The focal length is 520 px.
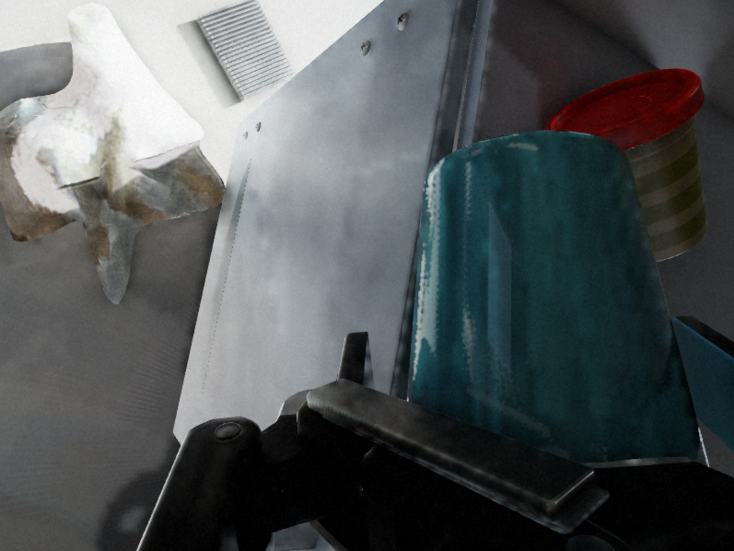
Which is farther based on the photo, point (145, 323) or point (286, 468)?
point (145, 323)

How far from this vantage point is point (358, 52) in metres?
0.245

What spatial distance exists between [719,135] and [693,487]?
237 millimetres

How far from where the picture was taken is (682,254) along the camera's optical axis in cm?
23.7

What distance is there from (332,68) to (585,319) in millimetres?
208

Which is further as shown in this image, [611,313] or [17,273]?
[17,273]

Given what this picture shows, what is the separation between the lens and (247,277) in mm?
328

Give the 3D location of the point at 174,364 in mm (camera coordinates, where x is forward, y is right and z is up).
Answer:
(477, -170, -78)

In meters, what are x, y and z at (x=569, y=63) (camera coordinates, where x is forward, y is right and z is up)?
(0.199, 0.079, 0.083)

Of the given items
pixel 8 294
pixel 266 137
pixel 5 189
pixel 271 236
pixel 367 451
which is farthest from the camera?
pixel 8 294

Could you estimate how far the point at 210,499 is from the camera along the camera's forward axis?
0.274 ft

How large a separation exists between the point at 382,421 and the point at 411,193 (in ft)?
0.349

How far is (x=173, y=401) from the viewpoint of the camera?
1.566ft

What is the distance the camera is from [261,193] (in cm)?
33.9

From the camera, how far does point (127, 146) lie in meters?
0.397

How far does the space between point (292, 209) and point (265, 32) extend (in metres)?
0.301

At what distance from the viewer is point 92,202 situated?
0.400 m

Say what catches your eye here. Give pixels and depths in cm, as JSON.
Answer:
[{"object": "heat sink", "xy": [238, 45], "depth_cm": 49.0}]
